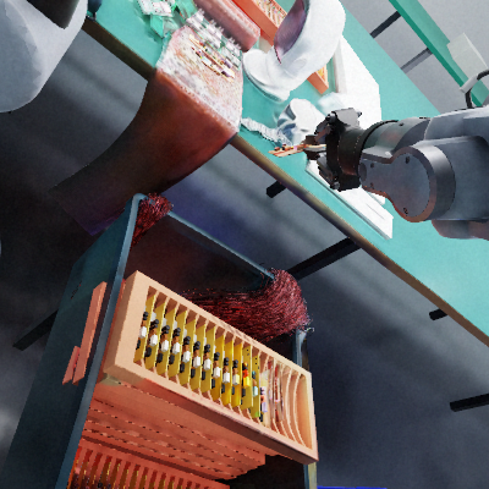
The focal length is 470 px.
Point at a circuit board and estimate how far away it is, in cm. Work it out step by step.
Position in the image: (219, 60)
Endpoints: (189, 34), (234, 72)
Size in the image = sqrt((234 - 189)**2 + (72 - 34)**2) = 59 px
Physical size ~ 10.3 cm
Depth = focal length * physical size / size in the image = 470 * 10.3 / 59 = 82.1 cm
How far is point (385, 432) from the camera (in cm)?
203.4
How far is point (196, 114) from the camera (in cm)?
73.2
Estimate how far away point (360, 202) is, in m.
0.943
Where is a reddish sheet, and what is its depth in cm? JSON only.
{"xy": [169, 126], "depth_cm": 76.1}
